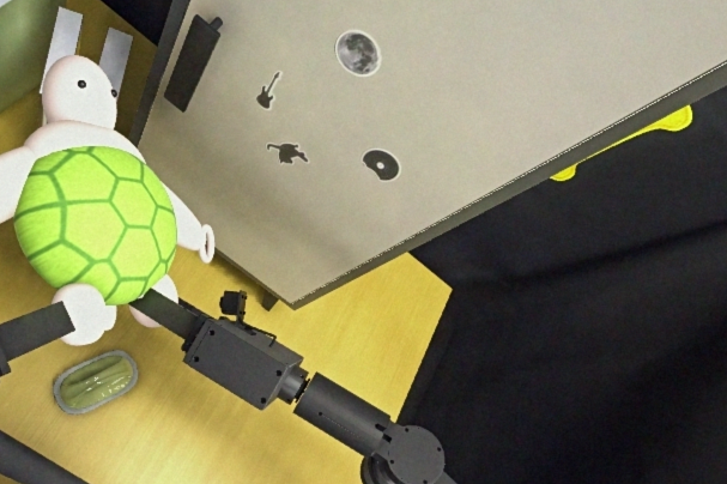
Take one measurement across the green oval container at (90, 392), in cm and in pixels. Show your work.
Actual span ≈ 7.8 cm
Edge pixels: (85, 362), (105, 402)
Apparent span = √((105 - 85)² + (402 - 362)²) = 45 px
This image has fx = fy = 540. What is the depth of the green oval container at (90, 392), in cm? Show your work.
Depth = focal length × actual span / apparent span = 540 × 7.8 / 45 = 93.6 cm
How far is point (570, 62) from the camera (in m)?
0.431
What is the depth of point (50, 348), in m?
0.942
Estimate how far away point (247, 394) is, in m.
0.464
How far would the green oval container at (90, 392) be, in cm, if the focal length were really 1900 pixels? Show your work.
Depth = focal length × actual span / apparent span = 1900 × 7.8 / 45 = 329.3 cm
